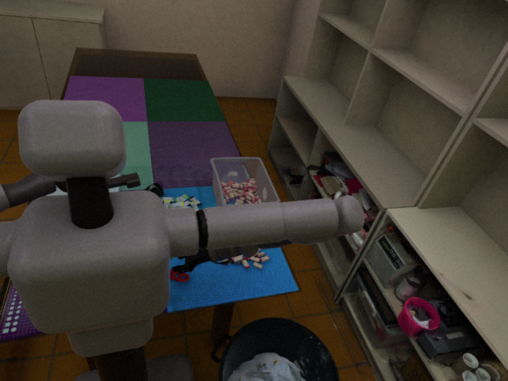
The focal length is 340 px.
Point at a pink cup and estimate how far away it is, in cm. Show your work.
Position in the image: (418, 311)
Endpoints: (410, 336), (428, 302)
Span in the image = sqrt((428 - 410)**2 + (336 - 302)**2) = 38 px
Actual span ~ 17.2 cm
Depth = focal length * actual span / span in the image = 340 * 17.2 / 38 = 153.9 cm
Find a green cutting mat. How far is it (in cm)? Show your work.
Position in the image: (198, 108)
Endpoints: (145, 99), (216, 99)
Span in the image = 216 - 145 = 71 px
Actual span ~ 44.6 cm
Depth = focal length * actual span / span in the image = 340 * 44.6 / 71 = 213.6 cm
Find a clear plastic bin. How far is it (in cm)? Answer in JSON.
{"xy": [227, 171], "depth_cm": 152.2}
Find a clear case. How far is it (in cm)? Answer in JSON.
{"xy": [362, 297], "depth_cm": 186.4}
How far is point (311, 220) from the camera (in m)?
0.730
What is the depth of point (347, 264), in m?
2.110
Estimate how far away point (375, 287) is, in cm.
181.5
